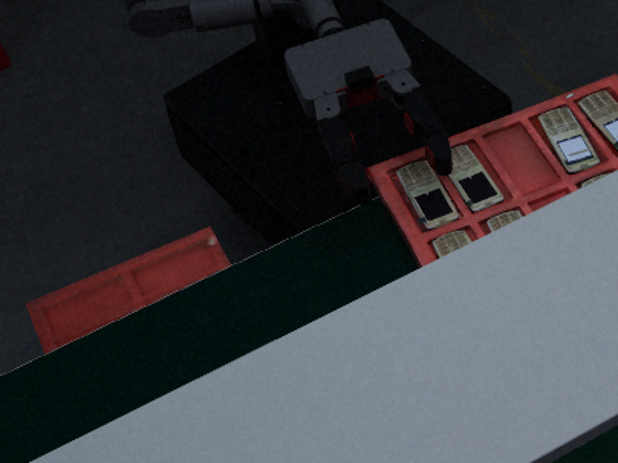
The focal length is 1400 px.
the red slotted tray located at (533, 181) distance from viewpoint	2.12 m
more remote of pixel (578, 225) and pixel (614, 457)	pixel (614, 457)
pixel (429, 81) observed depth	2.83 m
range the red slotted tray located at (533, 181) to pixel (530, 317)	0.84 m
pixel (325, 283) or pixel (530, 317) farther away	pixel (325, 283)
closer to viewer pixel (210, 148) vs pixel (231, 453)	pixel (231, 453)
